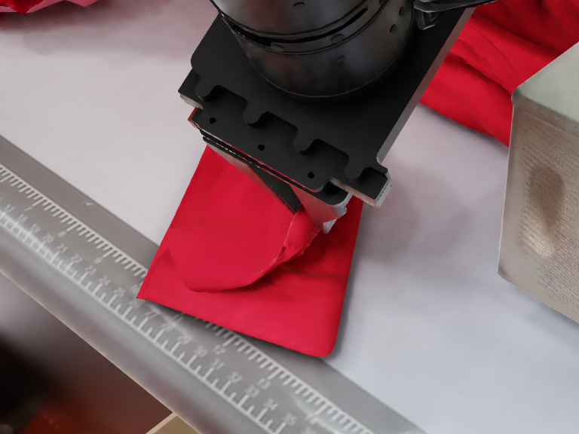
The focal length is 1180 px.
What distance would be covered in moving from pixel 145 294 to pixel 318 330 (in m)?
0.074

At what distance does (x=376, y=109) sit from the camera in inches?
15.02

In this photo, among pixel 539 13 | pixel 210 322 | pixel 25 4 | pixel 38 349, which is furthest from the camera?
pixel 38 349

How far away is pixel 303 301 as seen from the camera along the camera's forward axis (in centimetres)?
47.4

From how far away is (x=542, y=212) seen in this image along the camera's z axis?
0.429m

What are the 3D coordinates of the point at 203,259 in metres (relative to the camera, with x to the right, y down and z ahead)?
(-0.036, 0.018, 0.490)

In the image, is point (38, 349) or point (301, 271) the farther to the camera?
point (38, 349)

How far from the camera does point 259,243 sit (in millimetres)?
491

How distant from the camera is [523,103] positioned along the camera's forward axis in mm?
407

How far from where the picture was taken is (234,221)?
506mm

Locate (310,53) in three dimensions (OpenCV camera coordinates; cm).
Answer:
(0.6, -4.8, 34.2)

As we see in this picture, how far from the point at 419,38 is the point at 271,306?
138mm

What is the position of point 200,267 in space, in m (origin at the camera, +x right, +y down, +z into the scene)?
(-0.037, 0.021, 0.487)

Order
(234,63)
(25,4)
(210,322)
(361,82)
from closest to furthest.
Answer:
(361,82)
(234,63)
(210,322)
(25,4)

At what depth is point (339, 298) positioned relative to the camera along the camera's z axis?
1.559 ft

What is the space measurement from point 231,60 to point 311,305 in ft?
0.392

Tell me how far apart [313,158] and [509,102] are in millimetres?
180

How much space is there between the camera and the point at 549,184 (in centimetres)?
41.9

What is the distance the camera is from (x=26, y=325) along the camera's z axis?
3.076 ft

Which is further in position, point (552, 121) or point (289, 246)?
point (289, 246)

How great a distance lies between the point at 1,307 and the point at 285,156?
619 millimetres

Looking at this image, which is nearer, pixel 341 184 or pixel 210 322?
pixel 341 184

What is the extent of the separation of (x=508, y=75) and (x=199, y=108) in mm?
182
